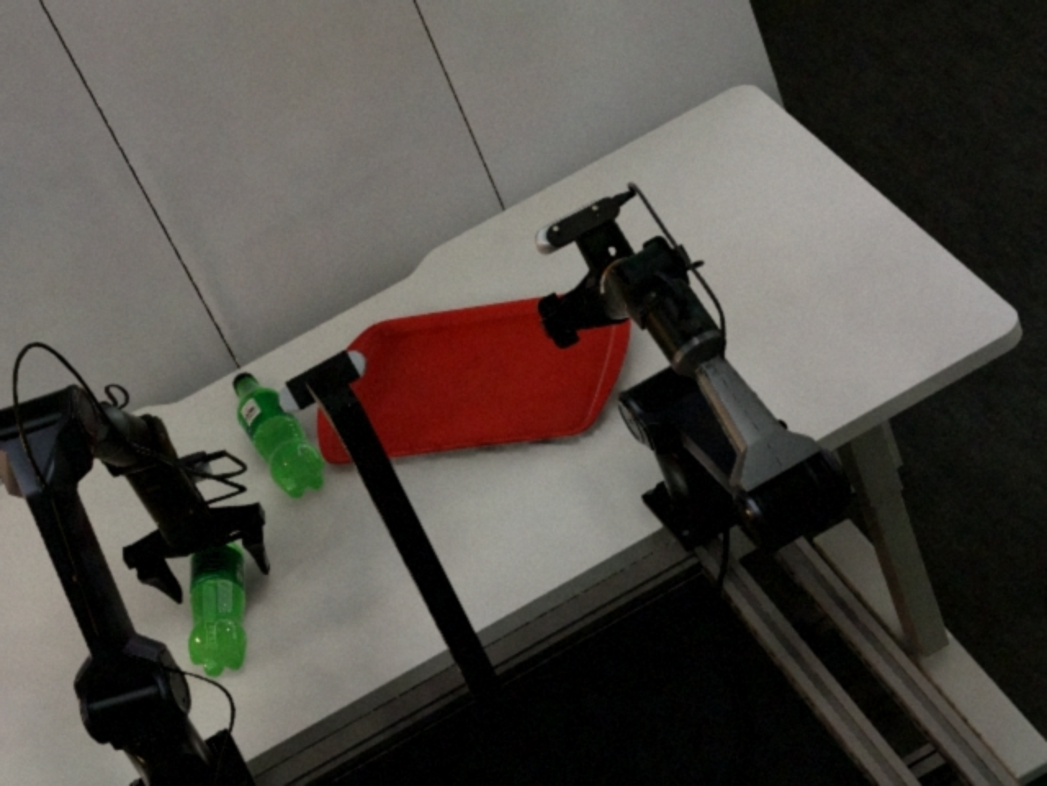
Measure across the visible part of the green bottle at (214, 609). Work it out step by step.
Physical size: about 5.8 cm
Edges: (191, 609), (243, 609)
Apparent size = 243 - 191 = 52 px
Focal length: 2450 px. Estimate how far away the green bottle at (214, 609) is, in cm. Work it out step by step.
Distance = focal length * physical size / apparent size = 2450 * 5.8 / 52 = 273.3 cm
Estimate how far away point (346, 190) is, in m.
3.12
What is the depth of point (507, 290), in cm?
307.8
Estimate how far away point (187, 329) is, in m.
3.13
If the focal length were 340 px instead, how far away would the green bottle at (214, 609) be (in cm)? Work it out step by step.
Distance = focal length * physical size / apparent size = 340 * 5.8 / 52 = 37.9 cm
